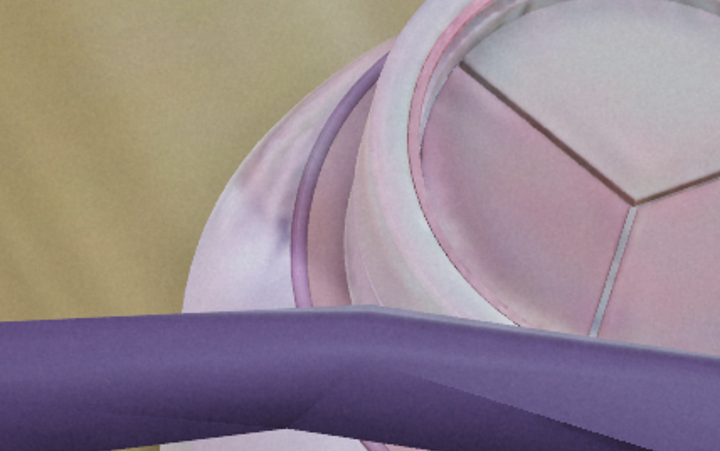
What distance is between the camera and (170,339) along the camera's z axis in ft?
0.90

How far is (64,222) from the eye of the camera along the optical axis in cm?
54.4

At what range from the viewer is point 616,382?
0.27 metres

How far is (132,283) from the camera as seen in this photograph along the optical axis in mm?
541

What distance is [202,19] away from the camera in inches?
21.97

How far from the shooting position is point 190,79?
55.4 cm

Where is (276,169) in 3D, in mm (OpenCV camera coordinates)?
(-7, -5, 500)

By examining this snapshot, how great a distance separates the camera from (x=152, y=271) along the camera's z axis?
0.54 metres

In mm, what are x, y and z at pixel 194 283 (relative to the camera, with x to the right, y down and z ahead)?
(-15, 5, 505)

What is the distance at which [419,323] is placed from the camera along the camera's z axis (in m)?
0.27

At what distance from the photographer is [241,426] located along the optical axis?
0.28 metres
